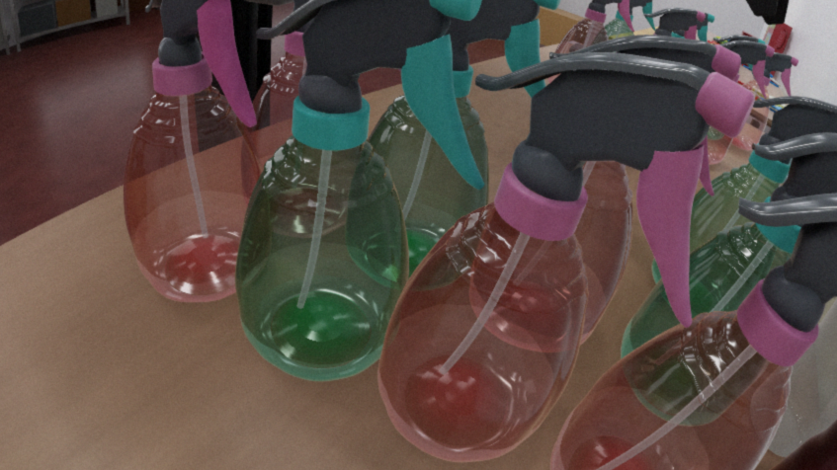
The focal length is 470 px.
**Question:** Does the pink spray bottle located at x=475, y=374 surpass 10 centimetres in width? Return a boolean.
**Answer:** false

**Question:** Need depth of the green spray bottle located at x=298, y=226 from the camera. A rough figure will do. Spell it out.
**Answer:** eighteen centimetres

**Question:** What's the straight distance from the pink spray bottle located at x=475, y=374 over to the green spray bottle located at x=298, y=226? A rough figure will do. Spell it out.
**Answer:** nine centimetres

